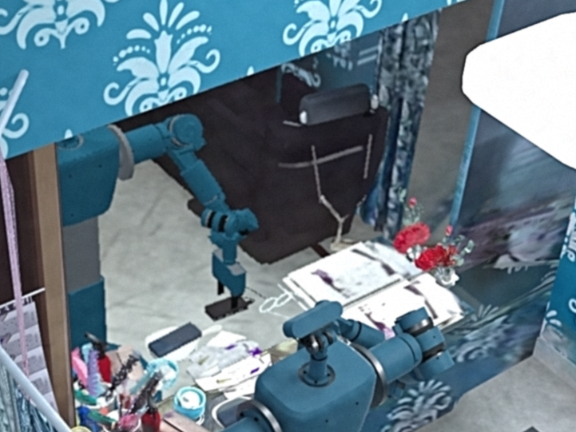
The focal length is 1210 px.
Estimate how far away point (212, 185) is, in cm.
323.5
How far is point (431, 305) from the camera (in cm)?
402.4
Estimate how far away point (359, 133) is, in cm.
349.5
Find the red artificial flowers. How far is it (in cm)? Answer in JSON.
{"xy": [442, 251], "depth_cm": 402.6}
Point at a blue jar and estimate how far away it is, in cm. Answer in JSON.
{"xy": [184, 400], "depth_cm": 362.2}
